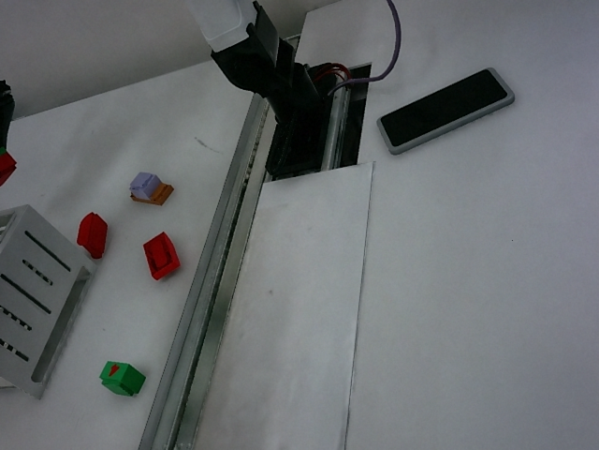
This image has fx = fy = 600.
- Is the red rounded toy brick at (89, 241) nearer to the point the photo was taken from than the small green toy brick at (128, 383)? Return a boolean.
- false
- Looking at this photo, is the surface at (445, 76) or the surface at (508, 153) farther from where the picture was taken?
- the surface at (445, 76)
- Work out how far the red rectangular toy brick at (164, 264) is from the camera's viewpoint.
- 714 millimeters
